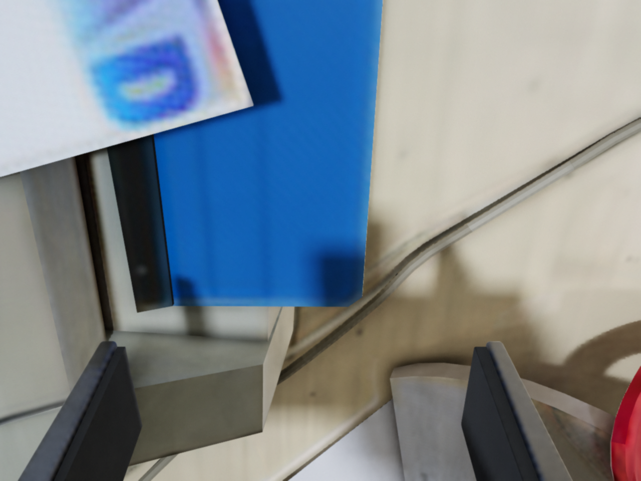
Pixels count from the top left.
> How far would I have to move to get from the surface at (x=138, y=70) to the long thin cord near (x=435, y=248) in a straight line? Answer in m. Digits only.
0.164
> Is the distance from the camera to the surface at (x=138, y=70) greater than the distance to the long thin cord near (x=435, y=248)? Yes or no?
No
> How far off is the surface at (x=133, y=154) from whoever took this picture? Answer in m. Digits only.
0.177
